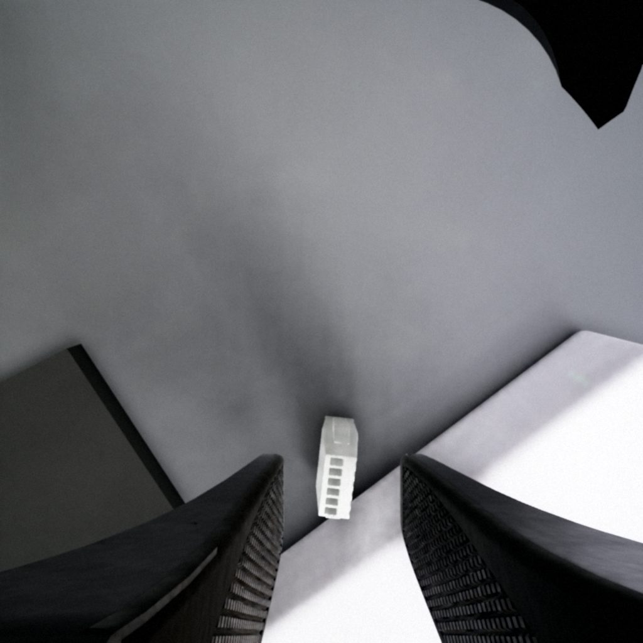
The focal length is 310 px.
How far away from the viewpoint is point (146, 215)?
0.10 m

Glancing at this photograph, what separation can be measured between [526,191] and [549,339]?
0.175ft

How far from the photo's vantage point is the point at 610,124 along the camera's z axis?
0.327 feet

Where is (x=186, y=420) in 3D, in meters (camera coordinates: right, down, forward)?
(-0.053, 0.039, 0.120)

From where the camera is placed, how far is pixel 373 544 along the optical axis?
0.324 ft

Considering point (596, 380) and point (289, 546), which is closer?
point (596, 380)

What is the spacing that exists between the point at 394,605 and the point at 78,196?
17.1 centimetres

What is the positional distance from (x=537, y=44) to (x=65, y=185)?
0.524 ft

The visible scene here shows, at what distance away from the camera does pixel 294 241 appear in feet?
0.35

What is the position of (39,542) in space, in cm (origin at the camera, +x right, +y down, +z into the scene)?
(-11.3, 8.8, 12.2)

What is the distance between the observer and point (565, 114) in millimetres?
99

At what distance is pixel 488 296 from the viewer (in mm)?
110

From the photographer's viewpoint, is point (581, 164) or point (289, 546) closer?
point (581, 164)

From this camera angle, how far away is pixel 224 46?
0.315 feet

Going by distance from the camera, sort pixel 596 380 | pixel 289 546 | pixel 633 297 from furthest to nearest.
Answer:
pixel 289 546
pixel 633 297
pixel 596 380

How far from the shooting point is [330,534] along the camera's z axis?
116 millimetres

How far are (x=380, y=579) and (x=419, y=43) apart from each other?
169 mm
